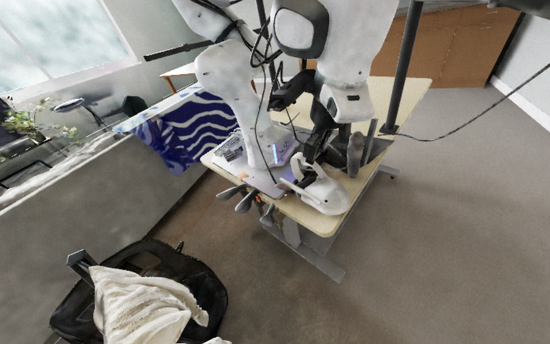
From the lens, the beige cloth seen at 166,310 is about 336 millimeters away.
Relative to the camera, the black chair seen at 83,258 sits at a depth of 389 millimeters.
The camera sees the surface at 146,209 at a depth of 1354 millimeters.
